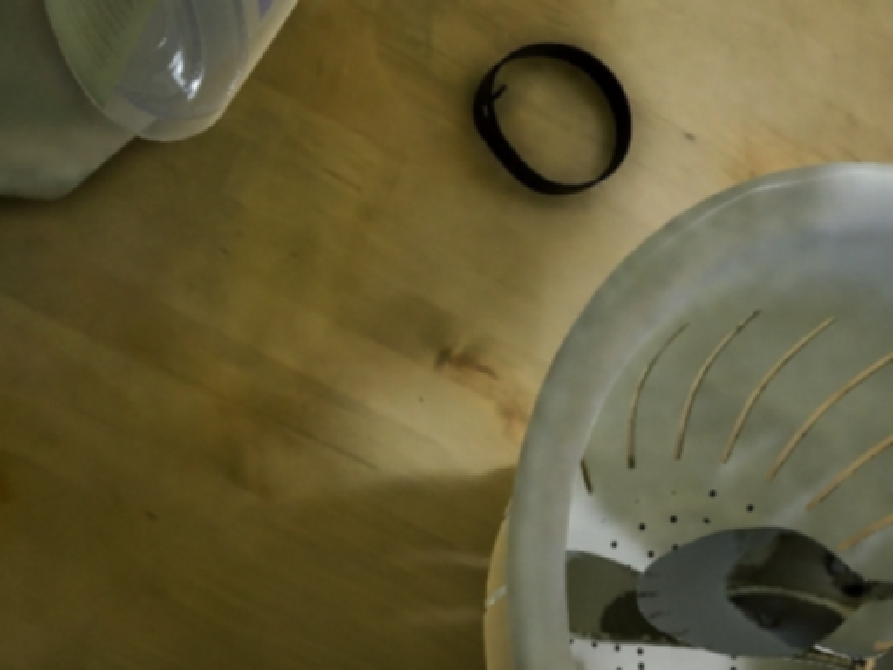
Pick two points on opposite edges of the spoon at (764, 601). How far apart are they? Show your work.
True size ~ 3.9 cm
Edges: (764, 526), (764, 657)
Size in the image = 657 - 526 = 131 px
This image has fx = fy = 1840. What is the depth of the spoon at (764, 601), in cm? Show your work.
Depth = focal length * true size / size in the image = 1840 * 3.9 / 131 = 54.8 cm
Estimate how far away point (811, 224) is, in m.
0.549
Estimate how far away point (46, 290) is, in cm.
61.6
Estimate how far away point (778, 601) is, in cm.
55.3
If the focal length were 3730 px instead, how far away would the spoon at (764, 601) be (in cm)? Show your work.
Depth = focal length * true size / size in the image = 3730 * 3.9 / 131 = 111.0 cm
